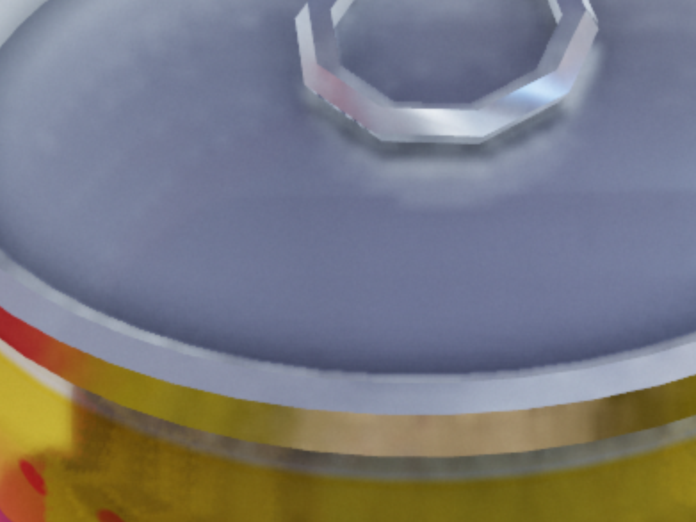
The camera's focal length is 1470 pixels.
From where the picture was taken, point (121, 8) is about 0.078m away.
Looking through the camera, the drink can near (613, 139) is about 0.065m away.
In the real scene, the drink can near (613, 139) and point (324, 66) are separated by 0.014m, point to point.
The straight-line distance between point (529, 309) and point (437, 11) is 0.022m.
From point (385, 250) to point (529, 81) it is 0.012m.
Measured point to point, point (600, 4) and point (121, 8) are 0.025m apart.
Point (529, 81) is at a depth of 0.066m.
